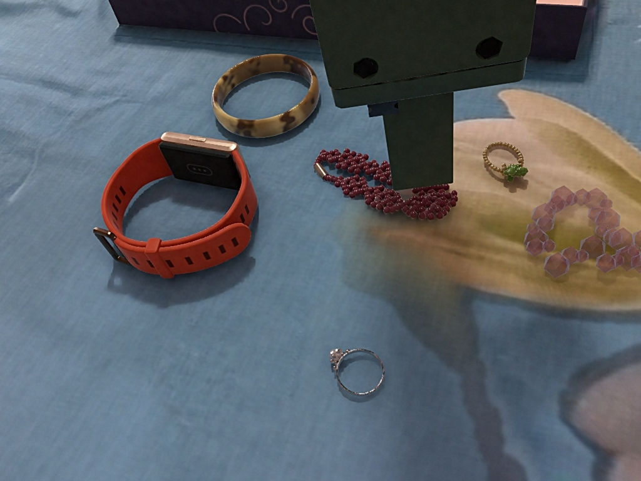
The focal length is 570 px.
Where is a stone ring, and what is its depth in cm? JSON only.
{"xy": [338, 354], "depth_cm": 22.5}
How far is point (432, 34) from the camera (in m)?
0.114
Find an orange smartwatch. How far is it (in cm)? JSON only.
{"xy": [168, 156], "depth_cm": 28.7}
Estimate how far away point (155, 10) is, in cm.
38.7
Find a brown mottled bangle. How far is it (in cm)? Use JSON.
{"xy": [266, 63], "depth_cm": 34.2}
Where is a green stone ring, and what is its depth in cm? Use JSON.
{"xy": [518, 170], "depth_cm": 26.3}
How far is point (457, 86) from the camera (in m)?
0.125
